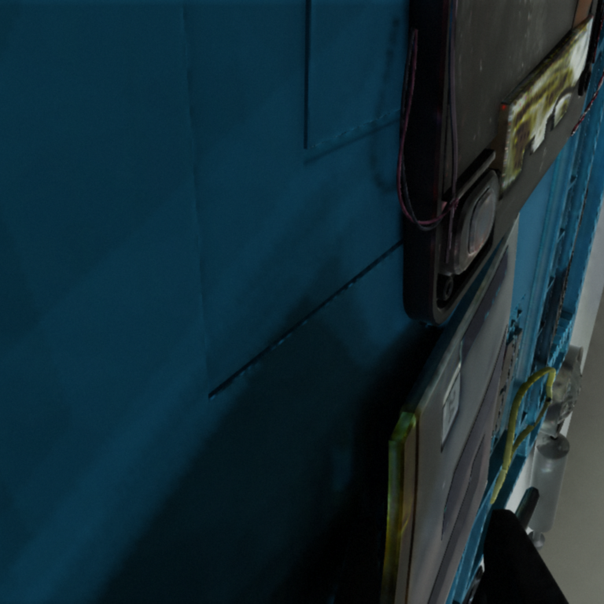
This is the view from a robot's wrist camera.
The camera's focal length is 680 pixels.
Query: Test item: indicate whether the yellow looped wire at pixel x=512, y=418 is located left or right of the gripper.
Result: right
Query: With 1.7 inches more along my pointing direction, would I still be short of the yellow looped wire at pixel x=512, y=418? Yes or no?
Result: yes
